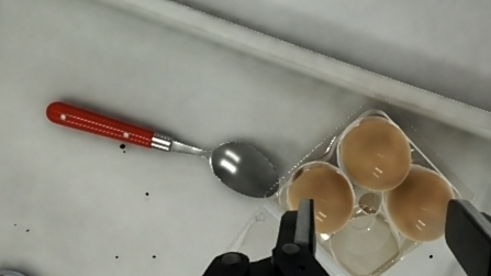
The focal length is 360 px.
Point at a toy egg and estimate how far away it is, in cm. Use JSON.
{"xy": [387, 154], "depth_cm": 21.6}
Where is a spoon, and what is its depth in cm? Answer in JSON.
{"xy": [254, 183], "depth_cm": 28.3}
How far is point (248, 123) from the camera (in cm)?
28.6
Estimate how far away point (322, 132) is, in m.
0.284
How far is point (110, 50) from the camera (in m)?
0.278
